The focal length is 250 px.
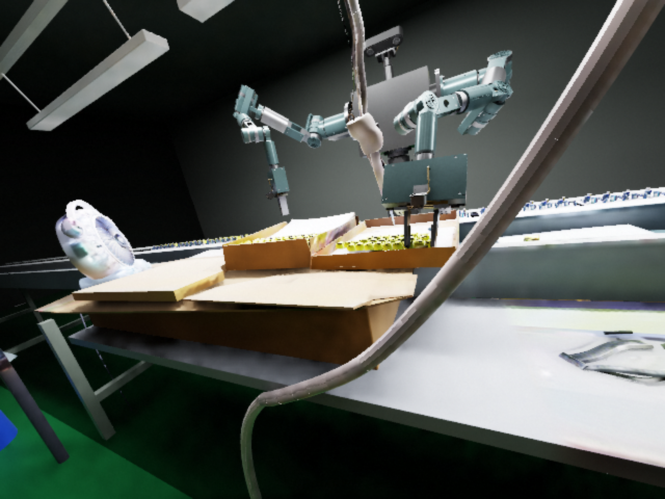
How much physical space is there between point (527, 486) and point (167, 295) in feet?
3.67

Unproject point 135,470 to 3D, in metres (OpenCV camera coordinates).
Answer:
(-0.805, 0.903, 1.009)

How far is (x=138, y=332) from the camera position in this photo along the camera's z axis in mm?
695

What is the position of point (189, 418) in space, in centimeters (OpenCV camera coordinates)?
(-70.1, 82.8, 121.0)

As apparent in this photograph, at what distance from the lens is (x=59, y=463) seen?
1104 mm

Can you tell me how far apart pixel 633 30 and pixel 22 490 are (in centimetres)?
203.8

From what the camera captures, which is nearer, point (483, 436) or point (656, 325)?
point (483, 436)

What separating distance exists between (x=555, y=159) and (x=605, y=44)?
66 mm

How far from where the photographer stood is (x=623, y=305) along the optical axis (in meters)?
0.43

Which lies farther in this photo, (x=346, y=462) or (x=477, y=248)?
(x=346, y=462)

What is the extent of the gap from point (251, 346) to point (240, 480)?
0.77 meters

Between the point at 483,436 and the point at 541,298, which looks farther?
the point at 541,298

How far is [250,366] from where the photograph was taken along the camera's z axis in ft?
1.53

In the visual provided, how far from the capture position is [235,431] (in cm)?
109.1

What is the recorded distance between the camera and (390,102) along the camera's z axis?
3.334 ft

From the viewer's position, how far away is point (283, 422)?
3.575 feet

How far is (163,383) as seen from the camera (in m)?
1.50
